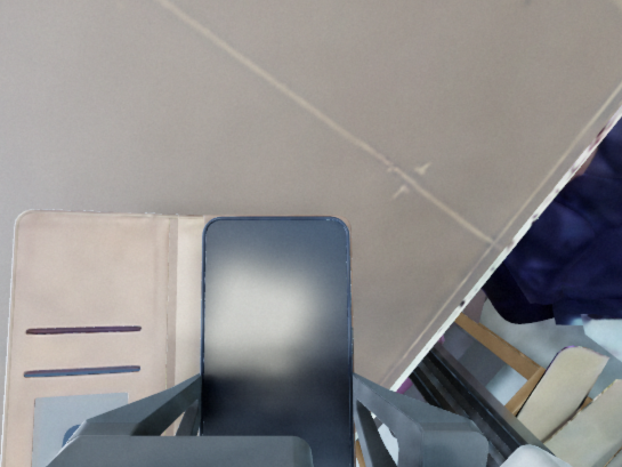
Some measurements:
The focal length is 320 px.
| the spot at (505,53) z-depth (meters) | 0.352 |
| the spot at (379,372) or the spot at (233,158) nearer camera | spot at (233,158) |
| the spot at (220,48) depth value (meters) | 0.295 |
